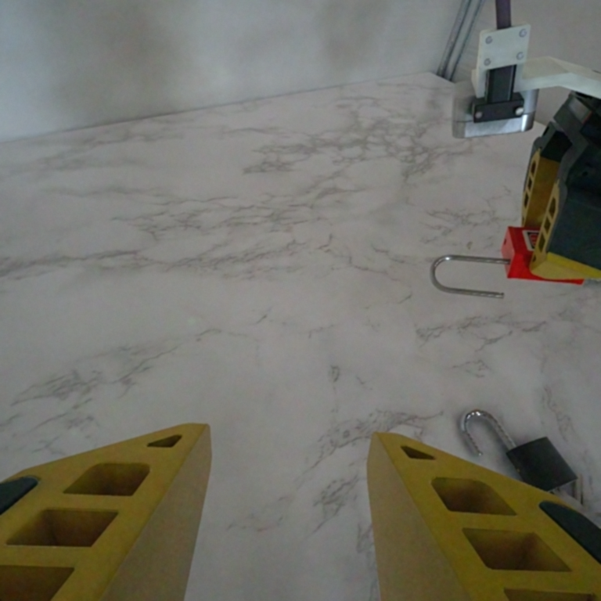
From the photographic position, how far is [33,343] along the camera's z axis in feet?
0.84

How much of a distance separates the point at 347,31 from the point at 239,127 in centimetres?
26.2

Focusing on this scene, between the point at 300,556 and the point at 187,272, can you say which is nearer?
the point at 300,556

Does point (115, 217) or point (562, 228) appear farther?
point (115, 217)

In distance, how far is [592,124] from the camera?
0.627ft

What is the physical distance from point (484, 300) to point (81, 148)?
0.46m

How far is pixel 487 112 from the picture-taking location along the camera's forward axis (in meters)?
0.19

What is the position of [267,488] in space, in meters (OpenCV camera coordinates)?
(-0.019, 0.108, 0.215)

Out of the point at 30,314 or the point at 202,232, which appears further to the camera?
the point at 202,232

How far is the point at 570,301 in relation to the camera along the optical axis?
1.166 ft

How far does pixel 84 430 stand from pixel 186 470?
0.19m

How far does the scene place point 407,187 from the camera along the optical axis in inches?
18.01

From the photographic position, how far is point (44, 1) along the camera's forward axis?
0.36 meters

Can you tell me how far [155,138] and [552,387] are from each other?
48.5 cm

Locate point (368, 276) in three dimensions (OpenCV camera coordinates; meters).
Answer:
(0.062, -0.022, 0.343)

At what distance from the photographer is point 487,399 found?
0.27m

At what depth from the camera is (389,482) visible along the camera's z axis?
0.241ft
